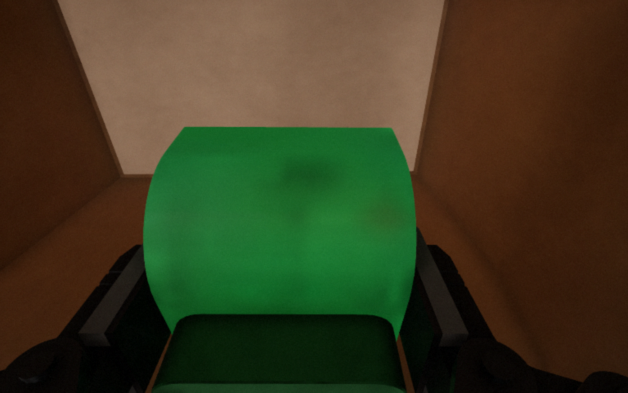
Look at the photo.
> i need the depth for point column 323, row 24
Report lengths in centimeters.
Approximately 22.5 centimetres.
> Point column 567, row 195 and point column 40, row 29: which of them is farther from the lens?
Point column 40, row 29.
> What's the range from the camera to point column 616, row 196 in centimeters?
Approximately 10.9 centimetres.
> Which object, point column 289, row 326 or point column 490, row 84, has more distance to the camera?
Point column 490, row 84.
